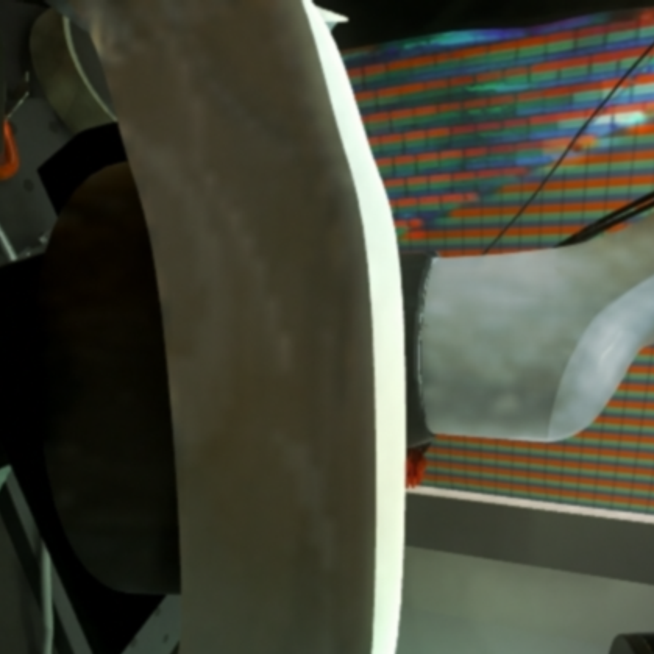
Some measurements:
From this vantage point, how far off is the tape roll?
About 26.5 cm.

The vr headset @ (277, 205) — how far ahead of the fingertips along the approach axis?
About 2.1 cm.

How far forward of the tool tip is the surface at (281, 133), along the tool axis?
About 2.2 cm.

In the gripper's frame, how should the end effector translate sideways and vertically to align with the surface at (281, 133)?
Left 0.1 cm, then up 6.7 cm.

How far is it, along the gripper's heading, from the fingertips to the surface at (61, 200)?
About 11.2 cm.

